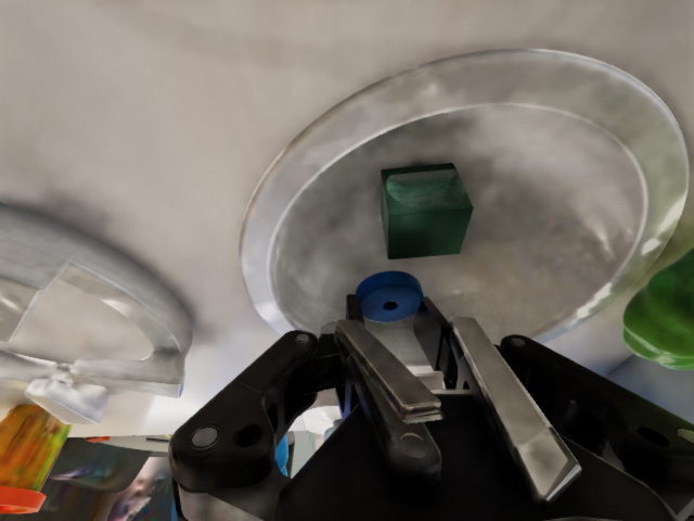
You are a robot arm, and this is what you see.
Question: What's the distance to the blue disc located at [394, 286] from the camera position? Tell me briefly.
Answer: The blue disc located at [394, 286] sits about 14.6 centimeters away.

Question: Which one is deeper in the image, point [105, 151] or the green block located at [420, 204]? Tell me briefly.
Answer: The green block located at [420, 204] is further.

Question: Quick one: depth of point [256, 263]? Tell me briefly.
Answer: It's roughly 11.5 centimeters from the lens.

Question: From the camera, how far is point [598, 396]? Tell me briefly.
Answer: Estimated at 9.1 centimeters.

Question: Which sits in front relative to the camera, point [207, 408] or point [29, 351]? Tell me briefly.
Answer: That's point [207, 408].

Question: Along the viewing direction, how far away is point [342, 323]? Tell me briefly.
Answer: Roughly 11.4 centimeters from the viewpoint.

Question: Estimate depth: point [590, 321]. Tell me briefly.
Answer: 15.2 centimeters.

